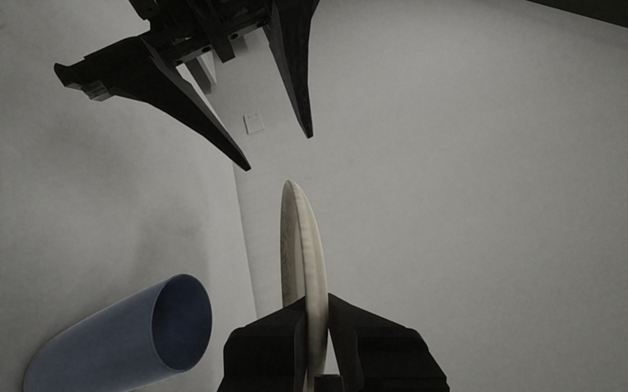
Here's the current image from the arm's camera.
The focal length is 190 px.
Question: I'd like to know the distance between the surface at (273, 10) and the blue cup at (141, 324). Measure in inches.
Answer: around 8.9 in

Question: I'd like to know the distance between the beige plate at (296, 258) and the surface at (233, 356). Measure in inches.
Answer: around 7.1 in

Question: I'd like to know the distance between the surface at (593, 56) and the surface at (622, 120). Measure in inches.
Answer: around 20.1 in

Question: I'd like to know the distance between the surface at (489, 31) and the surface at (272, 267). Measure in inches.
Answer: around 74.2 in

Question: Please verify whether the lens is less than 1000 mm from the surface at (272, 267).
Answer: yes

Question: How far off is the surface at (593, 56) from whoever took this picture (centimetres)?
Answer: around 95.9 cm

